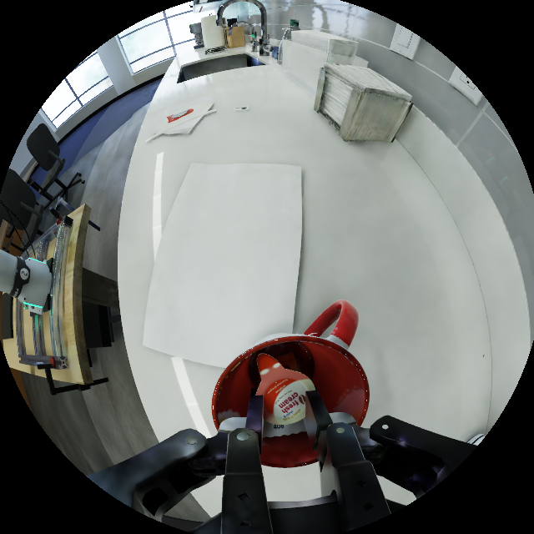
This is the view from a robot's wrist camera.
<question>move needed by the fingertips to reach the flat white sheet near 219,233, gripper frame</question>
<answer>left by 7.0 centimetres / up by 13.0 centimetres / forward by 12.9 centimetres</answer>
<question>Please report the left/right offset of the napkin holder near 370,113 from the gripper.</question>
<answer>right by 17.2 centimetres</answer>
<question>How far away along the pointing direction is the napkin holder near 370,113 from the gripper fingertips?</question>
<answer>10.8 centimetres</answer>
<question>State the up/down offset of the napkin holder near 370,113 from the gripper's pointing line in the tool frame.</question>
<answer>up by 35.6 centimetres</answer>
